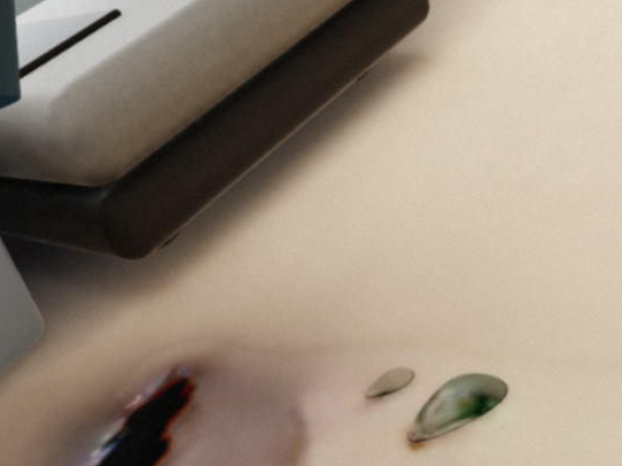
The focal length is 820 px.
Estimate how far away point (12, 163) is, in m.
0.742
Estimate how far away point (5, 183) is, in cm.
81.5
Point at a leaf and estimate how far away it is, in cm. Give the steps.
Position in the image: (459, 396)
Endpoints: (408, 430), (499, 378)
Size in the image = sqrt((499 - 408)^2 + (430 - 378)^2) = 105 px
Actual size: about 6.5 cm
Depth = focal length * actual size / size in the image = 820 * 6.5 / 105 = 50.8 cm
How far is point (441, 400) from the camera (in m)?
0.508
